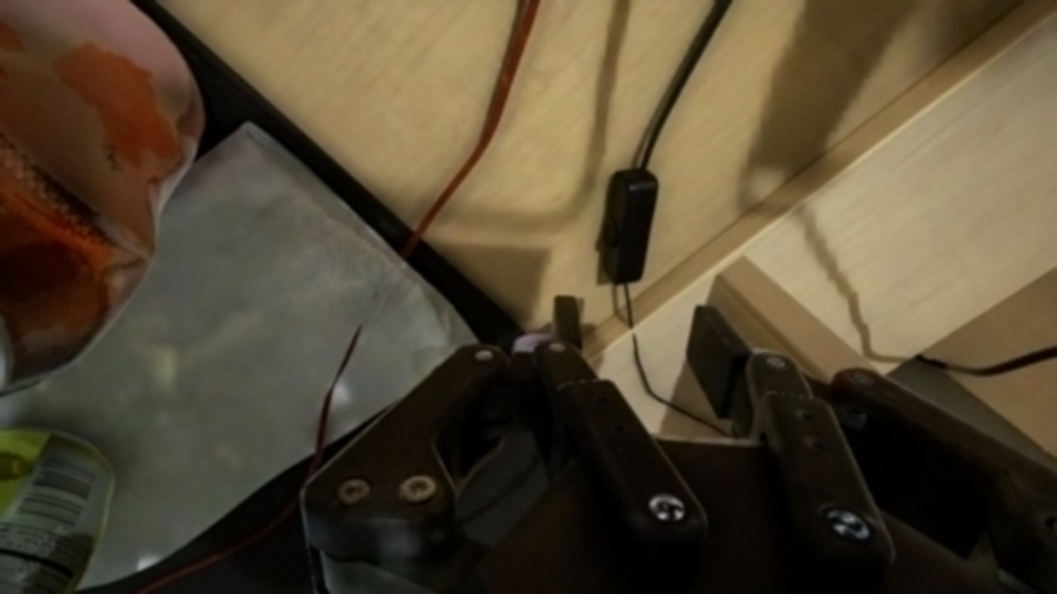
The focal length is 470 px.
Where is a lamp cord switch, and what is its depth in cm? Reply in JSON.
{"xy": [625, 242], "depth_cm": 22.4}
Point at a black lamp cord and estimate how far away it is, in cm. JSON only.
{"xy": [708, 35], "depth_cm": 18.6}
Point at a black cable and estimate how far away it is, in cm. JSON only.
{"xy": [1012, 366], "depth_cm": 26.4}
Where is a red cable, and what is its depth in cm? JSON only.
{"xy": [533, 6], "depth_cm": 15.2}
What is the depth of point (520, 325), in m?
0.27
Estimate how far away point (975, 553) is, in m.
0.09
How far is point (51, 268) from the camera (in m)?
0.07
